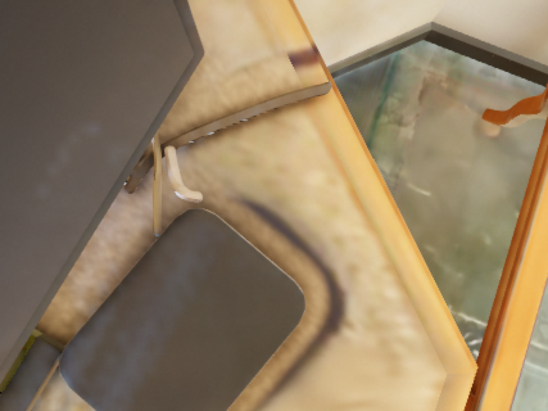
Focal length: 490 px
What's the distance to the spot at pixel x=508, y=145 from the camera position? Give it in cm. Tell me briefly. It's about 105.4 centimeters away.
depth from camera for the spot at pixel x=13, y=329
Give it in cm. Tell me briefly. 27.4 centimeters, roughly.
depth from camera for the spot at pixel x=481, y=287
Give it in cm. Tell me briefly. Its depth is about 103.7 centimeters.
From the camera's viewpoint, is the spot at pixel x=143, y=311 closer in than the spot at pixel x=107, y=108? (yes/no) No
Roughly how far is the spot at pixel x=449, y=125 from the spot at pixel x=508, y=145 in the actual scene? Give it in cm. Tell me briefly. Close to 13.3 centimeters.
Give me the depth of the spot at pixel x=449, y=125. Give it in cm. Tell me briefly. It's roughly 105.2 centimeters from the lens.
